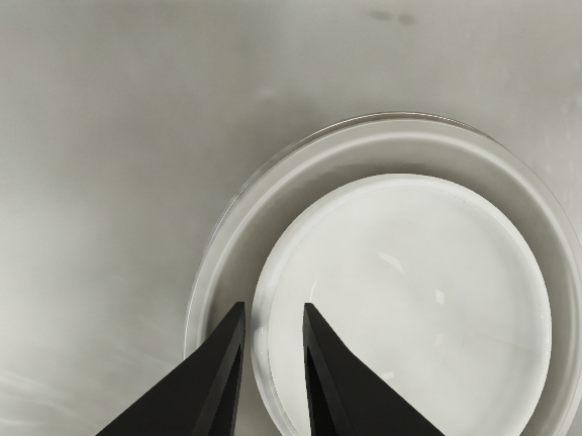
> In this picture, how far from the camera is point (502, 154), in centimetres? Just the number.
12.2
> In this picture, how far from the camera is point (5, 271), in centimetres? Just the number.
13.5
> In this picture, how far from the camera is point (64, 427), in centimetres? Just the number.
14.9
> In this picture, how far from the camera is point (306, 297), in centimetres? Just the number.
14.2
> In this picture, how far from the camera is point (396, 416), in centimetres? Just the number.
5.1
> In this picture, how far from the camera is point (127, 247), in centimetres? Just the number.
14.6
